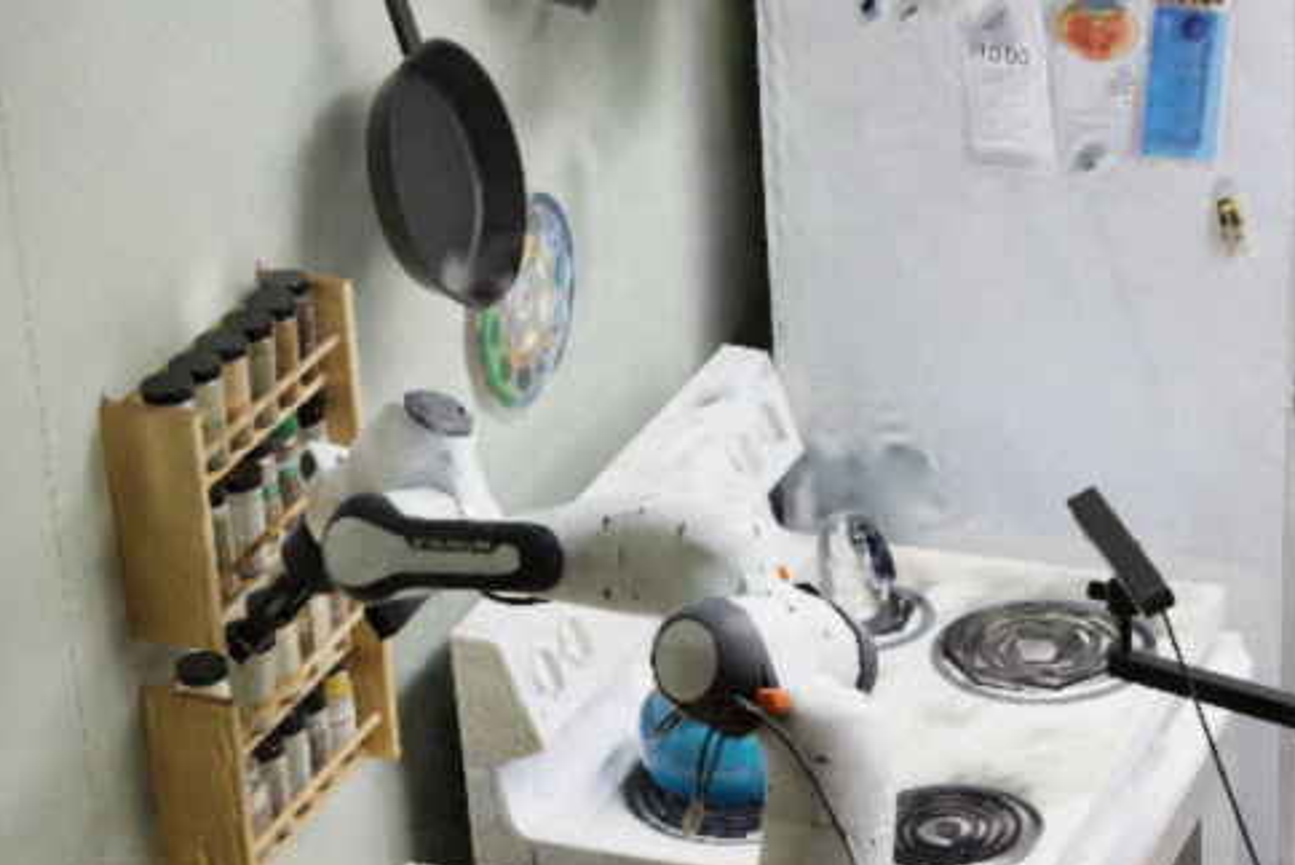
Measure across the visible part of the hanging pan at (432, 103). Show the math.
True span ≈ 26.9 cm
Edges: (445, 37), (445, 297)
Span in pixels = 297 - 37 = 260 px
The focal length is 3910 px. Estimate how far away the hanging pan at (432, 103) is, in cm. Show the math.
Distance = focal length × true span / span in pixels = 3910 × 26.9 / 260 = 404.5 cm
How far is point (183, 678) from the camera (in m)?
3.66
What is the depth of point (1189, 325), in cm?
450.7
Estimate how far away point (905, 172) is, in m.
4.57
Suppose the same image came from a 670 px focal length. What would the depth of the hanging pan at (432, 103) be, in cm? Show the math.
Distance = focal length × true span / span in pixels = 670 × 26.9 / 260 = 69.3 cm
